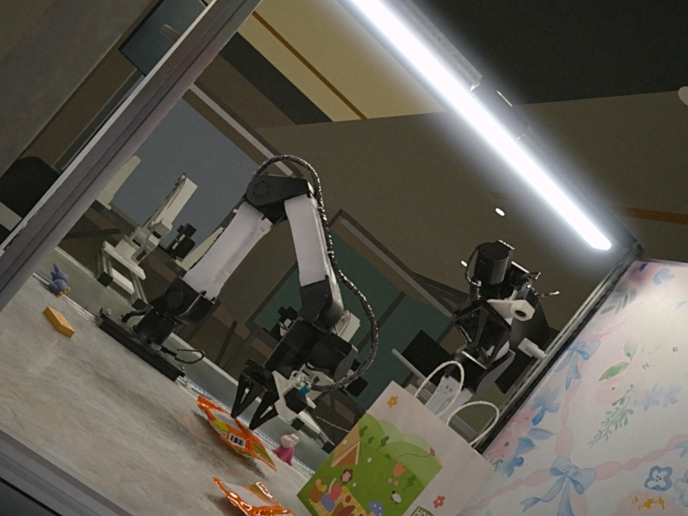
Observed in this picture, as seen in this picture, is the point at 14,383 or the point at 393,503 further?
the point at 393,503

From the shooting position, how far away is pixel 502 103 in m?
1.791

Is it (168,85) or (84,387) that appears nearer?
(168,85)

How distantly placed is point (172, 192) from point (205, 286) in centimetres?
83.9

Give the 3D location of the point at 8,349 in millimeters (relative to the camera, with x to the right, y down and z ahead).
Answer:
(-404, 110, 929)

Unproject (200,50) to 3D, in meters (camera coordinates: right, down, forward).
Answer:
(-0.129, -0.187, 0.702)

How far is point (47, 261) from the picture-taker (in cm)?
164.4

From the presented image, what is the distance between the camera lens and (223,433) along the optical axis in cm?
129.1

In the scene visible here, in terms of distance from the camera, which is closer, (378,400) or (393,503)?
(393,503)

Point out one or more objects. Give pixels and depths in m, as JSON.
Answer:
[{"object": "orange snack bag", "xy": [254, 508], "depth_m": 1.005}, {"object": "paper bag", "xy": [418, 470], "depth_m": 1.264}]

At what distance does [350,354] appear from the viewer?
1367 millimetres

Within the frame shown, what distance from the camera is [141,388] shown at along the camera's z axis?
125.8cm

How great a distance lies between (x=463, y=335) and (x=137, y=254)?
3.304 feet

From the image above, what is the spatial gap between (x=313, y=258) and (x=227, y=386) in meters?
0.630

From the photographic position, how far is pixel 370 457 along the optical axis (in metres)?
1.332

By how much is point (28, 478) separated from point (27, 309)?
1.604ft

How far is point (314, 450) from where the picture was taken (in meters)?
2.042

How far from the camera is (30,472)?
73.4 cm
